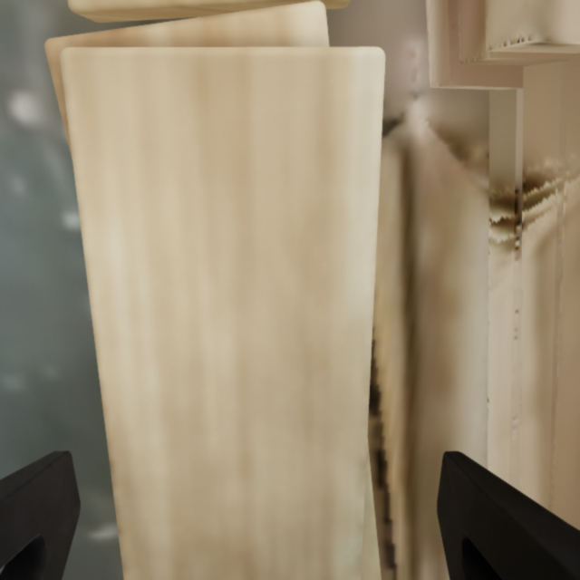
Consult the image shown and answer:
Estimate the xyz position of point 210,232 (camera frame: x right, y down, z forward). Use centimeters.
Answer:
(-1.3, -0.9, 9.0)

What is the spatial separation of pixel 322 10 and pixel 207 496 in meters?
0.089

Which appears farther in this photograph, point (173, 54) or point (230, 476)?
point (230, 476)

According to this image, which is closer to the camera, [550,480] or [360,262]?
[360,262]

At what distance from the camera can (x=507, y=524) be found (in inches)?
2.89

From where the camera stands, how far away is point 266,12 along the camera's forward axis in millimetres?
93

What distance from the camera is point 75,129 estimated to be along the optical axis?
0.278ft

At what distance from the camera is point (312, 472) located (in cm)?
10.4

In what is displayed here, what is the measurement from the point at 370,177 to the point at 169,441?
0.193ft

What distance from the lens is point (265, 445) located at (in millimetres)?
102

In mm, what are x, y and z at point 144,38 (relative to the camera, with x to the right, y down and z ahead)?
(-24, -42, 94)

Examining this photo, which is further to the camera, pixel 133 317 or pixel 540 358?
pixel 540 358

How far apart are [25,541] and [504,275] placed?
105 mm

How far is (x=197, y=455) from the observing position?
4.05 inches

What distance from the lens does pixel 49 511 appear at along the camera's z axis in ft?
0.304

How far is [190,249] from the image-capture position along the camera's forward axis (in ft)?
0.297
